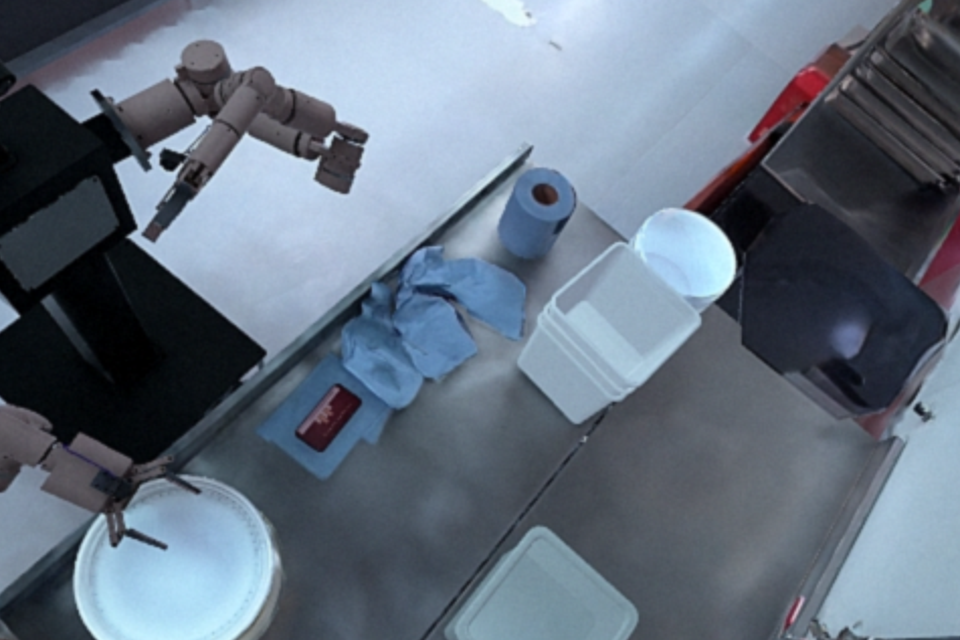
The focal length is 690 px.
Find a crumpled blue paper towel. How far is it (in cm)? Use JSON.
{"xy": [445, 350], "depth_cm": 156.0}
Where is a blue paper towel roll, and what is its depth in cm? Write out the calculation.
Position in the image: (534, 210)
Edges: (515, 254), (557, 172)
Span in pixels = √((557 − 515)² + (254 − 172)²) = 92 px
Real span ≈ 21.6 cm
Depth = focal length × real span / span in pixels = 690 × 21.6 / 92 = 162.0 cm
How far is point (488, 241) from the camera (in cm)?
170.2
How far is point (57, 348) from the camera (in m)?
1.94
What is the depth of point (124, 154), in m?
1.34
